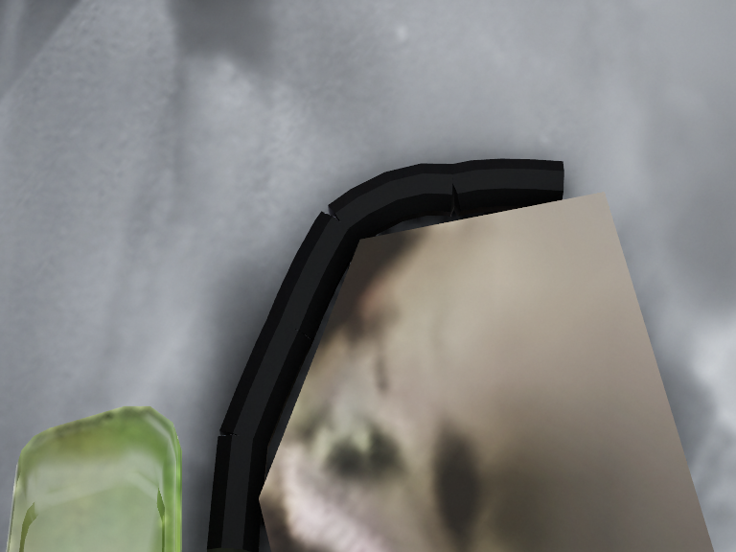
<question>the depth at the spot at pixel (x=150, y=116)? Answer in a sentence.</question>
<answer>From the look of it, the spot at pixel (x=150, y=116) is 90.3 centimetres from the camera.</answer>
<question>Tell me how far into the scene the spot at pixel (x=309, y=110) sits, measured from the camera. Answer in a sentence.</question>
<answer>Along the camera's viewing axis, the spot at pixel (x=309, y=110) is 90.3 centimetres out.</answer>
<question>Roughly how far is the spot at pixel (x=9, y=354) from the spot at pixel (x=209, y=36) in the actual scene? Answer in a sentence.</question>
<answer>The spot at pixel (x=9, y=354) and the spot at pixel (x=209, y=36) are 13.3 centimetres apart.</answer>
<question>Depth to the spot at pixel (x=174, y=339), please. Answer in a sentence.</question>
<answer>The spot at pixel (x=174, y=339) is at a depth of 87.9 centimetres.</answer>
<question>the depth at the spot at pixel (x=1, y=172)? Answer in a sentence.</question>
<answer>The estimated depth of the spot at pixel (x=1, y=172) from the camera is 89.8 centimetres.</answer>
